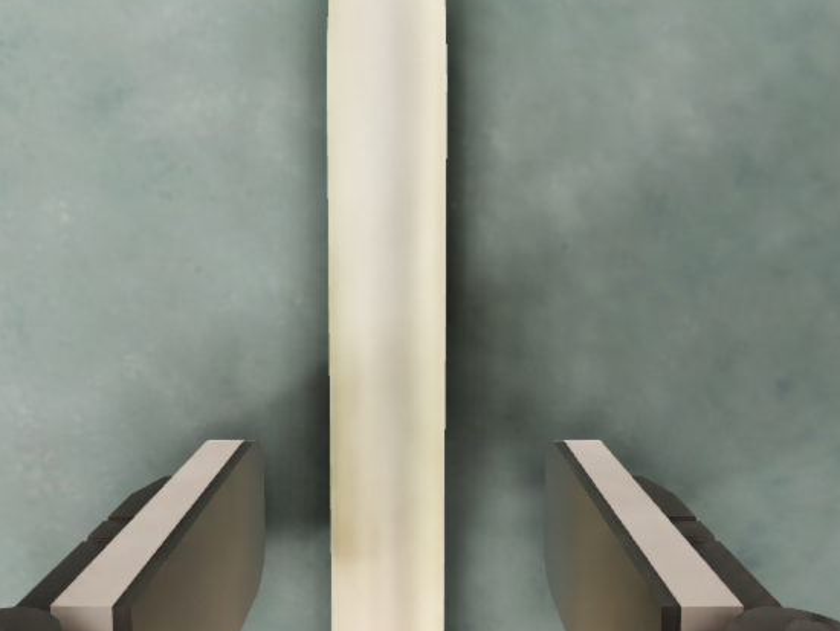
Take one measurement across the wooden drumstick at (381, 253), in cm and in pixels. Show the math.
Real size: about 1.6 cm
Endpoints: (328, 253), (445, 253)
Size in the image = 445 - 328 = 117 px
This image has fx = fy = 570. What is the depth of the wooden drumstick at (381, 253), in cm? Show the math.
Depth = focal length * real size / size in the image = 570 * 1.6 / 117 = 7.8 cm
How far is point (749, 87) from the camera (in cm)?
8.6
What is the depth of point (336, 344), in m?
0.075
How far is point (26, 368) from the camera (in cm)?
8.8
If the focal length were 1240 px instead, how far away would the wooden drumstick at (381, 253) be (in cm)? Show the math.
Depth = focal length * real size / size in the image = 1240 * 1.6 / 117 = 17.0 cm
